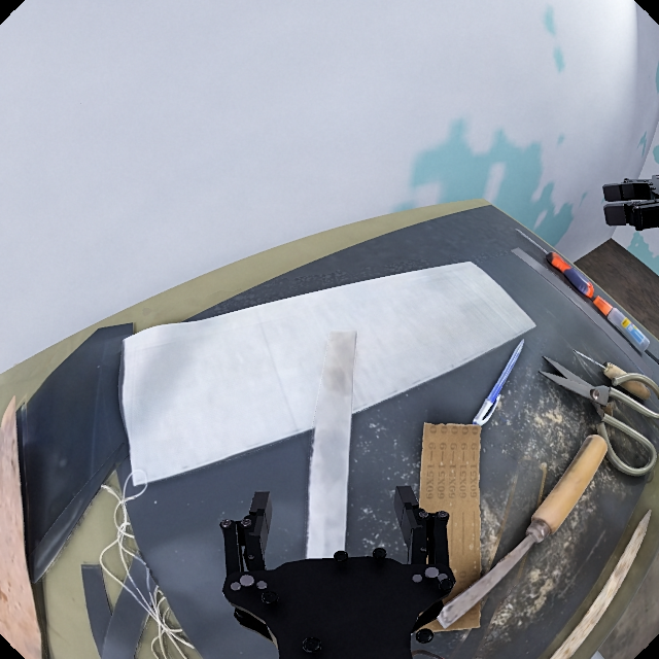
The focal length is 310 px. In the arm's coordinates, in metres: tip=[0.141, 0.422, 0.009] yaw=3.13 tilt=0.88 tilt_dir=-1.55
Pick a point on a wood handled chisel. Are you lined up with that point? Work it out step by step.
Wood handled chisel: at (593, 457)
Where the gripper would land, going straight down: (335, 514)
Gap right in the image ≈ 0.266 m
Gap up in the image ≈ -0.001 m
Image right, in the arm's axes = (cos(yaw), sin(yaw)) = (cos(3.13), sin(3.13)) = (-1.000, 0.012)
Image up, in the arm's axes = (-sin(yaw), cos(yaw)) = (-0.012, -1.000)
Move = gap right · image right + gap up · image up = 0.266 · (-1.000, 0.012) + (-0.001) · (-0.012, -1.000) = (-0.266, 0.004) m
New position = tip + move = (0.141, 0.422) + (-0.266, 0.004) = (-0.125, 0.426) m
Distance to move = √((-0.266)² + 0.004²) = 0.266 m
Lined up (within 0.02 m)? 0.266 ≥ 0.02, so no
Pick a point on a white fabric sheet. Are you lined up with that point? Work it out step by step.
White fabric sheet: at (256, 366)
Where the gripper would land, going straight down: (335, 514)
Gap right in the image ≈ -0.079 m
Gap up in the image ≈ 0.156 m
Image right, in the arm's axes = (cos(yaw), sin(yaw)) = (cos(3.13), sin(3.13)) = (-1.000, 0.012)
Image up, in the arm's axes = (-sin(yaw), cos(yaw)) = (-0.012, -1.000)
Move = gap right · image right + gap up · image up = -0.079 · (-1.000, 0.012) + 0.156 · (-0.012, -1.000) = (0.077, -0.157) m
New position = tip + move = (0.141, 0.422) + (0.077, -0.157) = (0.218, 0.265) m
Distance to move = √(0.077² + (-0.157)²) = 0.175 m
Lined up (within 0.02 m)? 0.175 ≥ 0.02, so no
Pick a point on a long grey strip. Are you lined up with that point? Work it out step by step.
Long grey strip: at (337, 436)
Where the gripper would land, going straight down: (335, 514)
Gap right in the image ≈ 0.005 m
Gap up in the image ≈ 0.073 m
Image right, in the arm's axes = (cos(yaw), sin(yaw)) = (cos(3.13), sin(3.13)) = (-1.000, 0.012)
Image up, in the arm's axes = (-sin(yaw), cos(yaw)) = (-0.012, -1.000)
Move = gap right · image right + gap up · image up = 0.005 · (-1.000, 0.012) + 0.073 · (-0.012, -1.000) = (-0.006, -0.073) m
New position = tip + move = (0.141, 0.422) + (-0.006, -0.073) = (0.135, 0.349) m
Distance to move = √((-0.006)² + (-0.073)²) = 0.073 m
Lined up (within 0.02 m)? 0.073 ≥ 0.02, so no
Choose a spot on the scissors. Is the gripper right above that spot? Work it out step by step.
Scissors: at (567, 382)
Where the gripper would land, going straight down: (335, 514)
Gap right in the image ≈ 0.286 m
Gap up in the image ≈ 0.098 m
Image right, in the arm's axes = (cos(yaw), sin(yaw)) = (cos(3.13), sin(3.13)) = (-1.000, 0.012)
Image up, in the arm's axes = (-sin(yaw), cos(yaw)) = (-0.012, -1.000)
Move = gap right · image right + gap up · image up = 0.286 · (-1.000, 0.012) + 0.098 · (-0.012, -1.000) = (-0.287, -0.095) m
New position = tip + move = (0.141, 0.422) + (-0.287, -0.095) = (-0.146, 0.327) m
Distance to move = √((-0.287)² + (-0.095)²) = 0.302 m
Lined up (within 0.02 m)? 0.302 ≥ 0.02, so no
